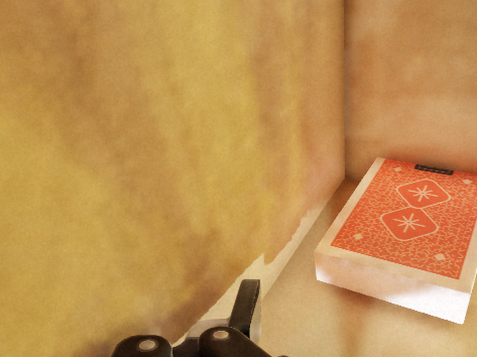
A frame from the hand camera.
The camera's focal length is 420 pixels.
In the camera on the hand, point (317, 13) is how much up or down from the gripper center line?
Up by 10.9 centimetres.
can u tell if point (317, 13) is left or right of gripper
Left.
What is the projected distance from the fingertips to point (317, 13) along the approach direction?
~4.5 centimetres.
